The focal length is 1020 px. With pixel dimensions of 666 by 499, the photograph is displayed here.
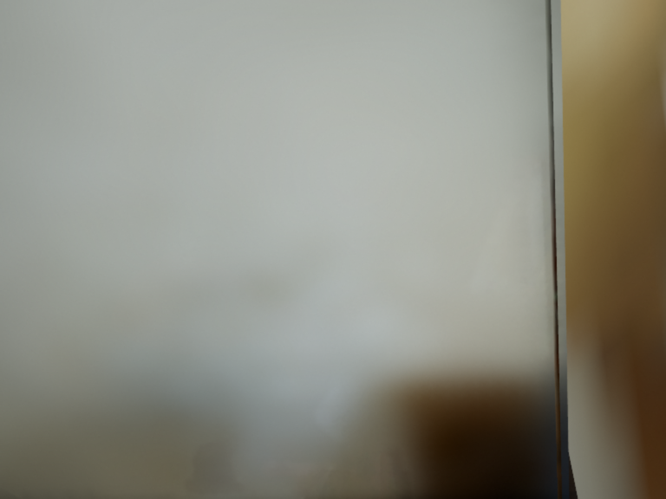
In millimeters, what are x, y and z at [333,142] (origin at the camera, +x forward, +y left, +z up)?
(2748, -1, 288)

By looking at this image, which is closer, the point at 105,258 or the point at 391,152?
the point at 391,152

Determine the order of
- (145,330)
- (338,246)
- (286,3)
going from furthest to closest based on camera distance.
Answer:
(145,330)
(338,246)
(286,3)

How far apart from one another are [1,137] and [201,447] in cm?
122.2

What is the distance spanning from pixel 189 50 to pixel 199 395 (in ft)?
3.84

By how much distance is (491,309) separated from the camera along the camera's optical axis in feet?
9.83

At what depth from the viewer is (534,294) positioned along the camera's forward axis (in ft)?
9.69

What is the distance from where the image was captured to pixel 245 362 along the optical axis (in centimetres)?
318.4

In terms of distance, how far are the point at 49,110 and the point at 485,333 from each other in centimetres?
140.0

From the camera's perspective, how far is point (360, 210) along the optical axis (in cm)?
285.5

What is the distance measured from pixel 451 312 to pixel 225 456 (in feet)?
3.13

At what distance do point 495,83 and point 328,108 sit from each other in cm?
44.0

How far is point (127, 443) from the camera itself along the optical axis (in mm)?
3414

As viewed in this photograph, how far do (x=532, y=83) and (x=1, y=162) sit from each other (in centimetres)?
147.6

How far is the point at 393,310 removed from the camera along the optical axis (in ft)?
9.94

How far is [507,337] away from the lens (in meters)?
3.04

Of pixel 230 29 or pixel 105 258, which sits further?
pixel 105 258

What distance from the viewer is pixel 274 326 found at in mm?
3098

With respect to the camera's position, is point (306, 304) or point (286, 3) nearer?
point (286, 3)

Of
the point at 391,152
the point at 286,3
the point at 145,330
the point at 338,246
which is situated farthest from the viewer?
the point at 145,330

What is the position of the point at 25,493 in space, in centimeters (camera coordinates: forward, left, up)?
(358.8, 108.0, -85.8)

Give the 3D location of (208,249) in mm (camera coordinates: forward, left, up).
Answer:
(2968, 362, 1)

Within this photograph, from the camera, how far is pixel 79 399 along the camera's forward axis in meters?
3.33
